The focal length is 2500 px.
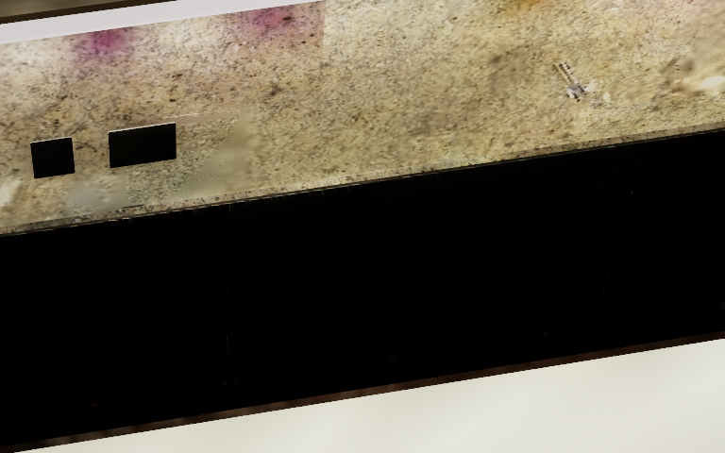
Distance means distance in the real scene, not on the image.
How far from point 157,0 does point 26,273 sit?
0.843 m

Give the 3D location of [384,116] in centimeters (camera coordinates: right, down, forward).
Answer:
(3.8, -19.1, 432.5)

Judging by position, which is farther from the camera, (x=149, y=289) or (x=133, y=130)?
(x=149, y=289)

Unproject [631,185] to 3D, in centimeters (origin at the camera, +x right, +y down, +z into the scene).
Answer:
(50.7, -7.8, 471.3)

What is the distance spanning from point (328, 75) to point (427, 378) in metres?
1.240

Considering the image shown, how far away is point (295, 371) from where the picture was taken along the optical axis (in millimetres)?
5101

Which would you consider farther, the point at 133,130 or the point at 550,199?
the point at 550,199

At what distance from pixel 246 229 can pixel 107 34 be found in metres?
0.715

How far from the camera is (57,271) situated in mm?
4549

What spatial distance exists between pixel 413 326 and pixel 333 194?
60.0cm

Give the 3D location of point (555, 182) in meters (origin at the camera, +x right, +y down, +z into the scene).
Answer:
(0.359, -0.082, 4.644)

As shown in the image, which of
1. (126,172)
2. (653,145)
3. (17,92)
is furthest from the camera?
(653,145)

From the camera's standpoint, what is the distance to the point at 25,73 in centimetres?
399.1

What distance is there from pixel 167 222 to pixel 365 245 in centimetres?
42.4

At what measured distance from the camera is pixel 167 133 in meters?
4.226

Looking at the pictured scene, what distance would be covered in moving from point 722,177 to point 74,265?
48.93 inches

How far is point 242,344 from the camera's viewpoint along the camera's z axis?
4950 millimetres

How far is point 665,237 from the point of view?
16.156 ft

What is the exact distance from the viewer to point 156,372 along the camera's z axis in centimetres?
497.6

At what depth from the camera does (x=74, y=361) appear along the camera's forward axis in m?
4.866

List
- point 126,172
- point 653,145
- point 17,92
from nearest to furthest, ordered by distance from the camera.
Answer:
point 17,92 < point 126,172 < point 653,145

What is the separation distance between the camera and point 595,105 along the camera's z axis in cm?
443.7
